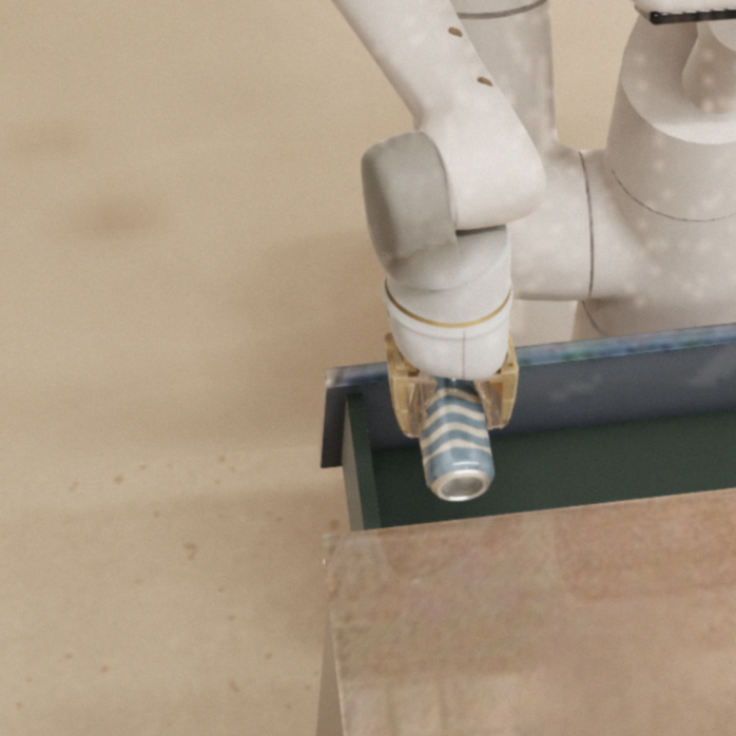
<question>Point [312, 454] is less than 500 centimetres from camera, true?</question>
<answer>yes</answer>
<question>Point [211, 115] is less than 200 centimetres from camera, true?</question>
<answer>no</answer>
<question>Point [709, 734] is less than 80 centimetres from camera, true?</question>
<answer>no</answer>
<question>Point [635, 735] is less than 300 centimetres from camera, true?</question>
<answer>yes</answer>
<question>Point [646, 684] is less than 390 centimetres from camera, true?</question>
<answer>yes</answer>
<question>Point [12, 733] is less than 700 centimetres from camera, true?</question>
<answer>yes</answer>
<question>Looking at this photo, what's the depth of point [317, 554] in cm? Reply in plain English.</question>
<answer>It's 289 centimetres away.</answer>
